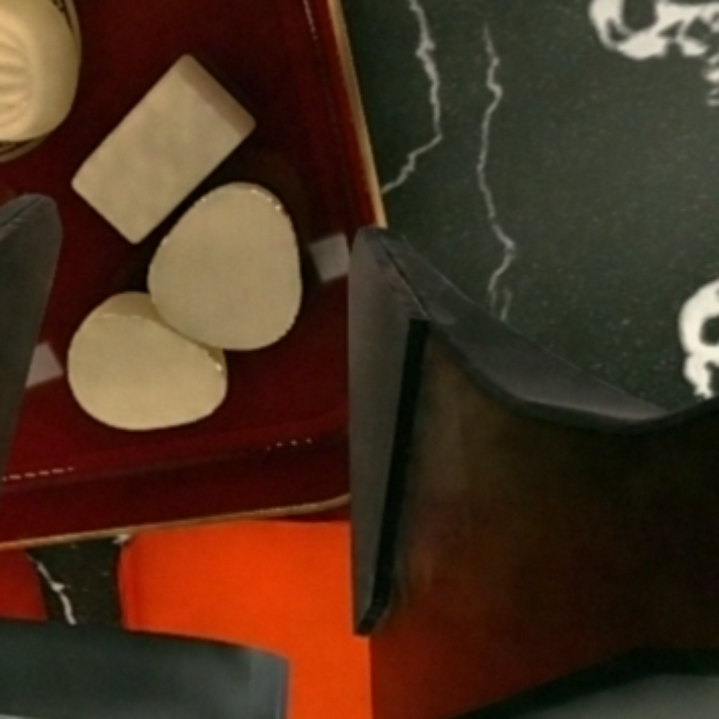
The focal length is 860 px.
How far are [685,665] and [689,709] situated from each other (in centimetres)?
1.7

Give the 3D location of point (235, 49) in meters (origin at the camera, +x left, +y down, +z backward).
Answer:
(0.026, -0.064, -0.171)

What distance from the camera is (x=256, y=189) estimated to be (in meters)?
0.170

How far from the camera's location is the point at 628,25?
174 mm

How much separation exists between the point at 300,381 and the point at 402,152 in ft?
0.194

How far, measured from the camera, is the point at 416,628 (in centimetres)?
10.2

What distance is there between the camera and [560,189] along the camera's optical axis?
7.45 inches

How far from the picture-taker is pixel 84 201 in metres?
0.186

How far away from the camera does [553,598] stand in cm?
6.5

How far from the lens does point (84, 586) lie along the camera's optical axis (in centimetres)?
24.3

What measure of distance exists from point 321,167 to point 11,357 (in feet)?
0.277

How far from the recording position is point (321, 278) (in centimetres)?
19.5

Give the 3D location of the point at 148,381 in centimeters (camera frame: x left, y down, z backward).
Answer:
(4.8, 0.5, -19.1)
